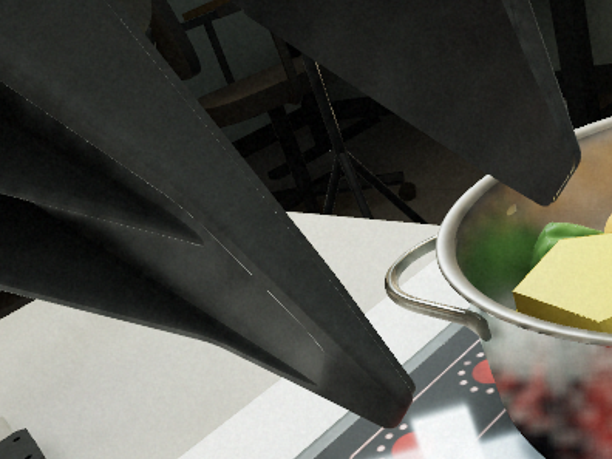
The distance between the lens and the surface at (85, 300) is 8.8 centimetres.
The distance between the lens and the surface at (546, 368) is 11.6 centimetres.
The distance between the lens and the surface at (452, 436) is 16.3 centimetres.
